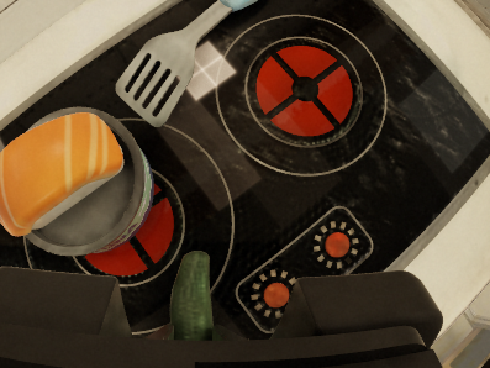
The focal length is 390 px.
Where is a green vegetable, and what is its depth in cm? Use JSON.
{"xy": [195, 305], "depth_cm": 14.8}
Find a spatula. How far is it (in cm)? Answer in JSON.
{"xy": [182, 54], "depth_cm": 18.8}
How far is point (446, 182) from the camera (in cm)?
17.4
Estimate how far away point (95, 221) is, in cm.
16.3
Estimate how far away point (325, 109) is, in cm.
19.0
